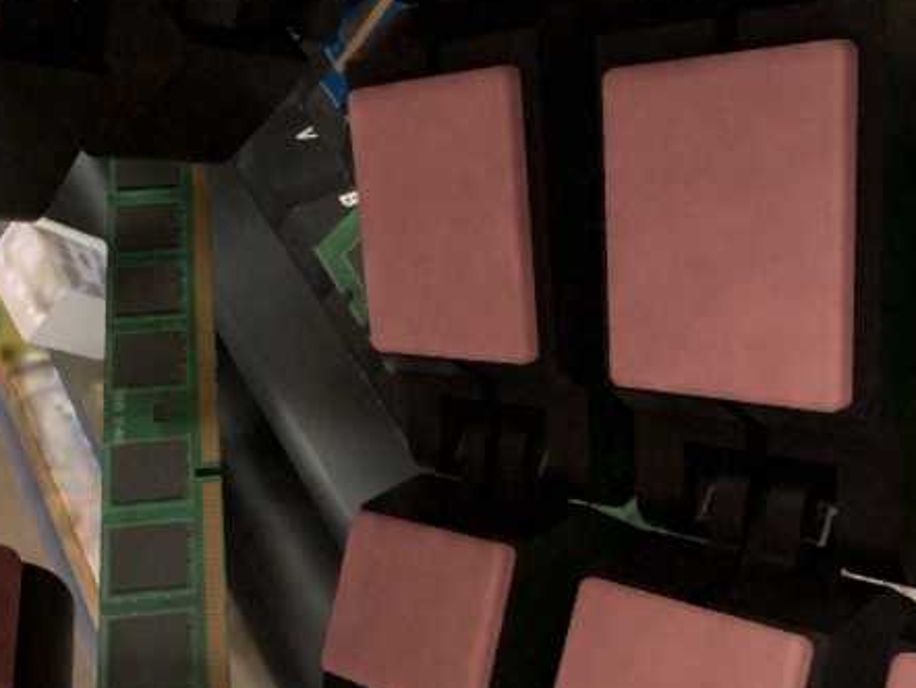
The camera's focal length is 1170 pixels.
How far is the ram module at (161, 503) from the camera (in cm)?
17.7
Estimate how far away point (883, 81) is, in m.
0.089
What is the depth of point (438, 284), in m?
0.124
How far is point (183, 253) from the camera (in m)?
0.208
